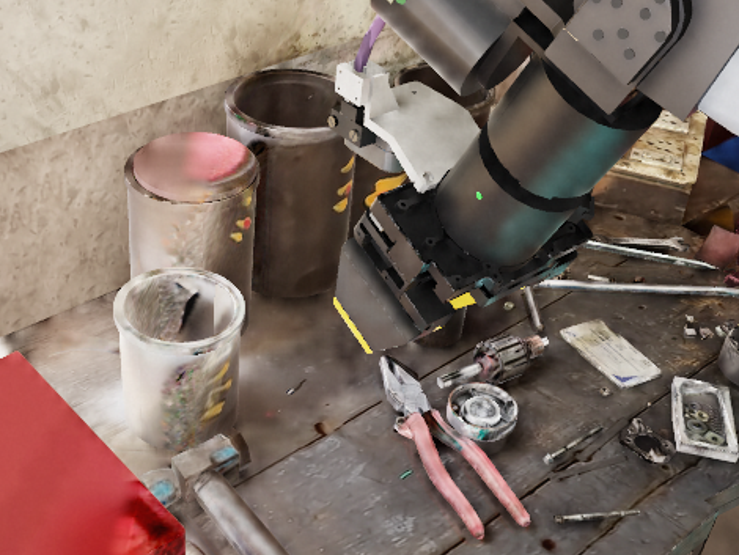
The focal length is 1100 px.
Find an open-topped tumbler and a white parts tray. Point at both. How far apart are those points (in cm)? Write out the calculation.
Open-topped tumbler: at (203, 326), depth ~ 92.9 cm
White parts tray: at (709, 400), depth ~ 96.3 cm
Offset in the image plane ~ 44.8 cm
Depth offset = 96.3 - 92.9 = 3.4 cm
Distance = sqrt(offset in the image plane**2 + depth offset**2) = sqrt(44.8**2 + 3.4**2) = 44.9 cm
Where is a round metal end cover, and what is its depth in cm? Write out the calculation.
Pixel: (492, 420)
Opposite edges: (446, 412), (518, 412)
Span in the image = 518 - 446 = 72 px
Real span ~ 6.0 cm
Depth = focal length * real span / span in the image = 1100 * 6.0 / 72 = 91.7 cm
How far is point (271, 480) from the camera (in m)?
0.874
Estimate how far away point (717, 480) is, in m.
0.895
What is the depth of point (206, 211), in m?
0.894
